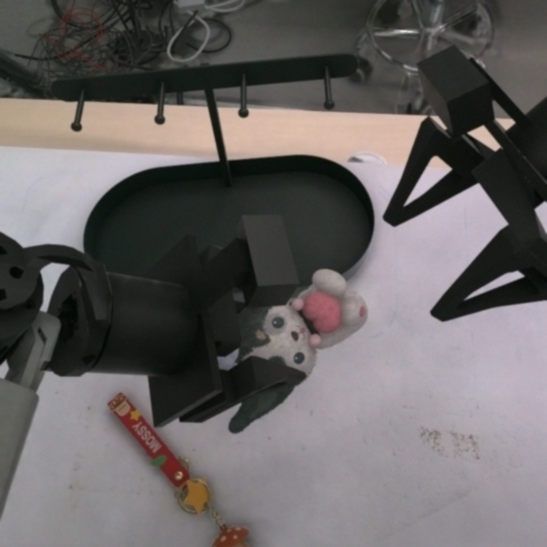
Give an estimate of the distance between the red strap keychain near (134, 423) and point (34, 264). Use centimetres. Reply in plain English. The straight-line distance between the red strap keychain near (134, 423) and point (34, 264) is 28.6 cm.
Which one is more in the foreground, the red strap keychain near (134, 423) or point (508, 300)? Reply in plain English. Depth-wise, of the red strap keychain near (134, 423) and point (508, 300), the nearer is point (508, 300).
Estimate the real-world distance between point (508, 300) and point (481, 155). Use centimetres. Reply in plain English. The straight-line distance between point (508, 300) and point (481, 155) is 11.2 cm.
Let me know the depth of point (280, 176). Use centimetres. Reply in plain English. From where the picture was taken, point (280, 176) is about 63.2 cm away.
what depth is point (481, 155) at
Use centimetres. Reply in plain English. The distance from the camera to point (481, 155) comes out to 40.2 cm.
